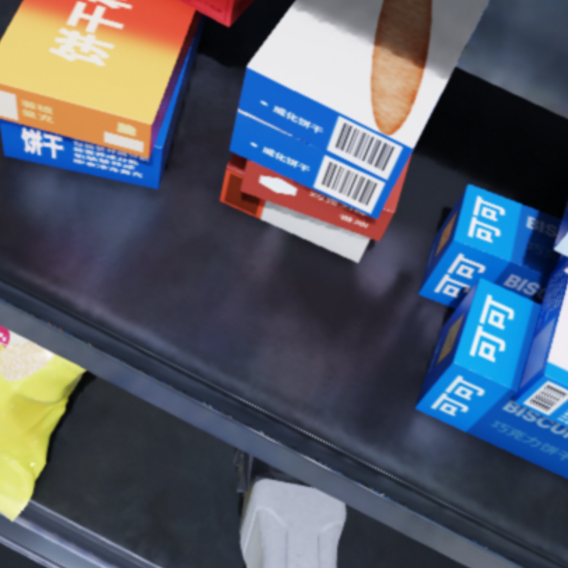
Checking: how far is the orange box @ (x=84, y=10) from my camera right now?
=> around 43.2 cm
What distance separates the white biscuit box @ (x=323, y=53) from the camera?
=> around 37.4 cm
In the actual world, the white biscuit box @ (x=323, y=53) is how far from the orange box @ (x=84, y=10)?
=> around 13.9 cm
Which is the closer of the two, the spot at pixel (x=307, y=487) or the spot at pixel (x=500, y=272)?
=> the spot at pixel (x=500, y=272)
Depth of the spot at pixel (x=483, y=449) from the viewer?
=> around 42.3 cm
From the camera, how far is the spot at pixel (x=463, y=260)?
=> around 42.3 cm
the spot at pixel (x=330, y=554) or the spot at pixel (x=60, y=168) nearer to camera
=> the spot at pixel (x=60, y=168)
